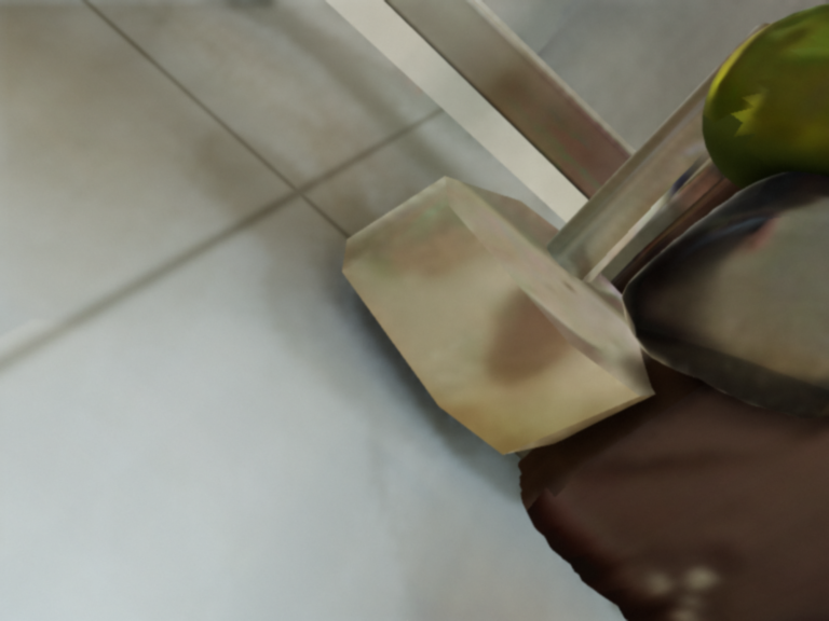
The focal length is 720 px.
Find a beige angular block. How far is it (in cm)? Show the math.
Location: (454, 287)
Edges: (417, 194), (585, 427)
Size in pixels = √((585 − 417)² + (427 − 194)²) = 287 px
Physical size ≈ 13.5 cm
Distance = focal length × physical size / size in pixels = 720 × 13.5 / 287 = 33.9 cm
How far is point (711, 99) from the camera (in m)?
0.30
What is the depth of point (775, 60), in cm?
27.1
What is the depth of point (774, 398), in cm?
26.4
